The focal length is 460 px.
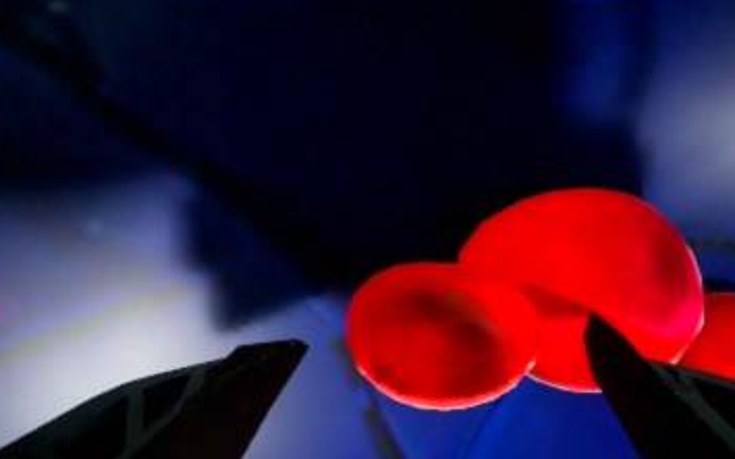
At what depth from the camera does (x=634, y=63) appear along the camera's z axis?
18.0cm

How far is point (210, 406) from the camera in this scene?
91 millimetres

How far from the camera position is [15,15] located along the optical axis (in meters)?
0.144

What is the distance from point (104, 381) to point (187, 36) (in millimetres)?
107

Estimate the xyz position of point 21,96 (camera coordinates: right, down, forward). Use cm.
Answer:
(-9.2, -3.6, 14.5)

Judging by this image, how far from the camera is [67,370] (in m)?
0.150

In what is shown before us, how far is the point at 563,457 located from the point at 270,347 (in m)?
0.145

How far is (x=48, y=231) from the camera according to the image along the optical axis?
0.483 ft

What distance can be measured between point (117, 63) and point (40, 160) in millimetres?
35

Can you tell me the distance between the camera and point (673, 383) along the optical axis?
3.11 inches

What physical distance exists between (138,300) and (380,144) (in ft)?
0.297

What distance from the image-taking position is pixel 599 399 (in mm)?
184

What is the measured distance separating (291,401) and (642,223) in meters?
0.132

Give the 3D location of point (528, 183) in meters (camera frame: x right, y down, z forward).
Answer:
(0.065, -0.018, 0.173)

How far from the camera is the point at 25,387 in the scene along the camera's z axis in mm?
148

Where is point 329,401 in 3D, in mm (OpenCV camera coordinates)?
(-11, 61, 163)

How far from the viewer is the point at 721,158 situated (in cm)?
19.0
